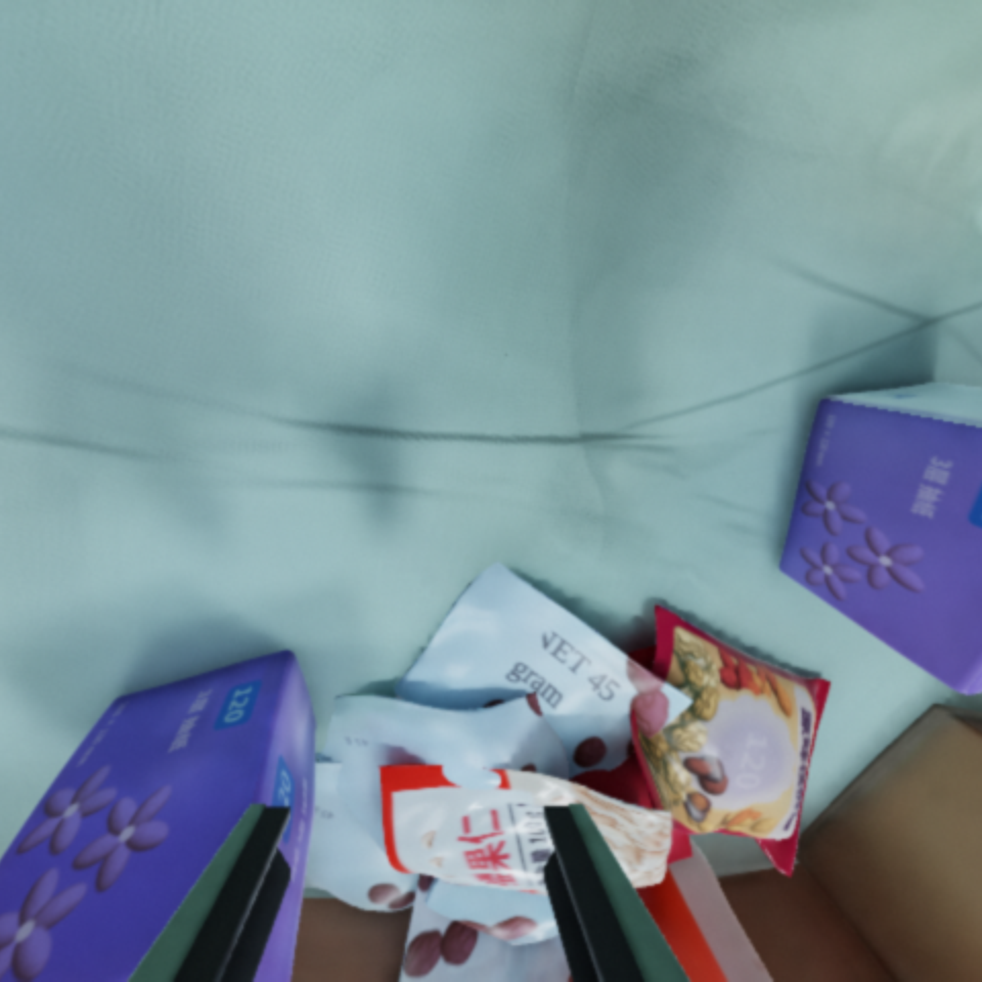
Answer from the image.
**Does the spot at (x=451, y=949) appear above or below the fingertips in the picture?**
Below

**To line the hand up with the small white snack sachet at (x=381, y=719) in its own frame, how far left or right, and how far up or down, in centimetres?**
Left 2.7cm, down 3.8cm

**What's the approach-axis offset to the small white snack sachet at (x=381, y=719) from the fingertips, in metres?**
Approx. 0.119m

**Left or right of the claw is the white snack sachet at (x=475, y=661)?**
Right

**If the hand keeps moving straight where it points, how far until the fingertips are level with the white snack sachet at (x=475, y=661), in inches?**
Approx. 4.3in

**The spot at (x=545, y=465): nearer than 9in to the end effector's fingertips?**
Yes

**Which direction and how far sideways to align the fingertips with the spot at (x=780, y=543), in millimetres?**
Right 229mm

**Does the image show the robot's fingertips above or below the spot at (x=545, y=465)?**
Below

